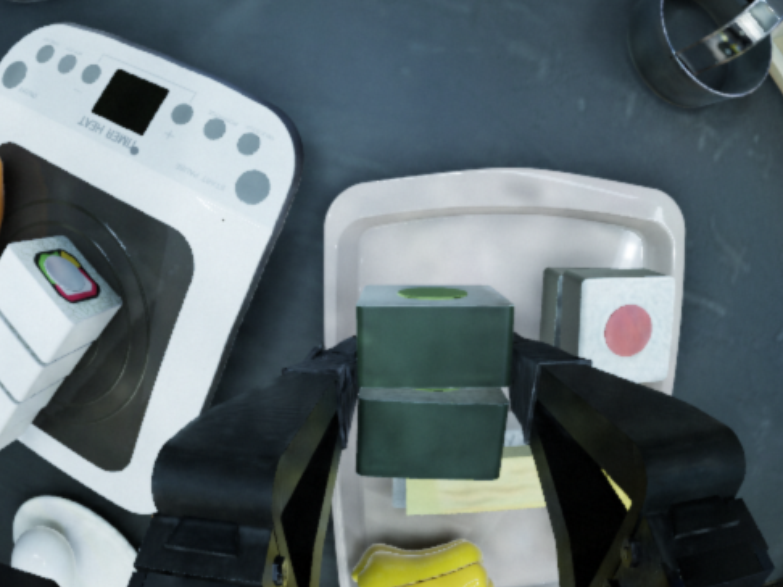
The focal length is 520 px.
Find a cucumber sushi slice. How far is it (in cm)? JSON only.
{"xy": [456, 345], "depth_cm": 11.9}
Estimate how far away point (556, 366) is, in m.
0.11
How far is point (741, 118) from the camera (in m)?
0.20
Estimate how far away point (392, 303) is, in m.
0.12
